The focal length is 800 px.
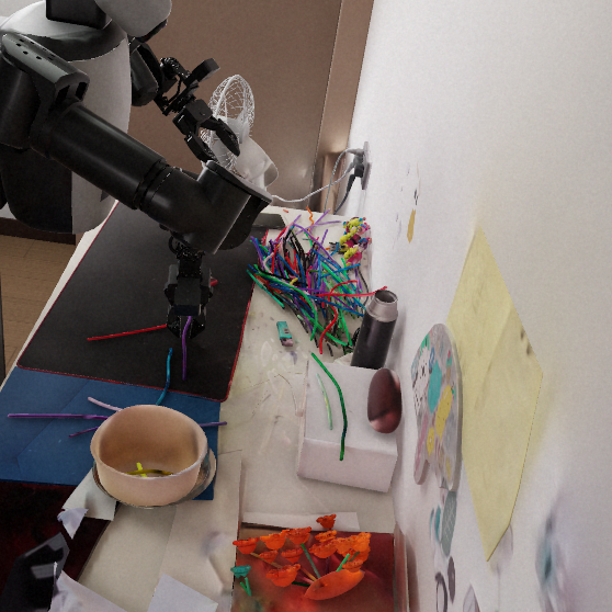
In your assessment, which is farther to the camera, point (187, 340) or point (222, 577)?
point (187, 340)

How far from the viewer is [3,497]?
3.955 ft

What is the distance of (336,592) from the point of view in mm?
1121

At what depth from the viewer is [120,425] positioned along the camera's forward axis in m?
1.269

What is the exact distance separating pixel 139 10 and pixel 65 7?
0.417 ft

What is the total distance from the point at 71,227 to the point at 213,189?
36.8 cm

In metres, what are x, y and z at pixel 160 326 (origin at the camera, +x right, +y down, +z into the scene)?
(-0.300, 0.042, 1.651)

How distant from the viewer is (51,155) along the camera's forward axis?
3.594 feet

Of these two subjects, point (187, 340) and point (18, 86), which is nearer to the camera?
point (18, 86)

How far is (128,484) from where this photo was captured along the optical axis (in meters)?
1.156

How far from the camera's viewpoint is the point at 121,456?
50.56 inches

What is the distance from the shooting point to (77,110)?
1.082 metres

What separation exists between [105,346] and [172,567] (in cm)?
55.6

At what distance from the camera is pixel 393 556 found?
1.224 metres

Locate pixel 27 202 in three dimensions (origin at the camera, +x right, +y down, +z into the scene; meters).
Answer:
(-0.453, -0.169, 1.303)

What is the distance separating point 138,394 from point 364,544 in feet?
1.774

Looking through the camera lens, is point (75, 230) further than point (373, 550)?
Yes
